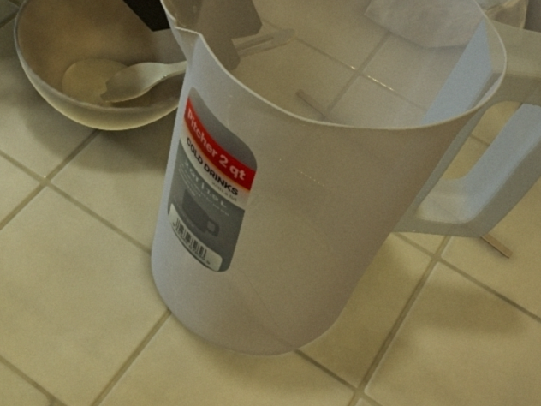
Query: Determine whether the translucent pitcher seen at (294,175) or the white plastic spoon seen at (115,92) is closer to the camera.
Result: the translucent pitcher
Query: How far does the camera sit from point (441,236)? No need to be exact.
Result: roughly 58 cm
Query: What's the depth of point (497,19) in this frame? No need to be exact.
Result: roughly 67 cm
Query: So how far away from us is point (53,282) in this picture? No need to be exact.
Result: roughly 49 cm
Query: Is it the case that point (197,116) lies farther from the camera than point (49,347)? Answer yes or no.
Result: no
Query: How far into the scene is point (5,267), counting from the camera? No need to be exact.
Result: roughly 49 cm
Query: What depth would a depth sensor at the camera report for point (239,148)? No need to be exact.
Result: roughly 36 cm
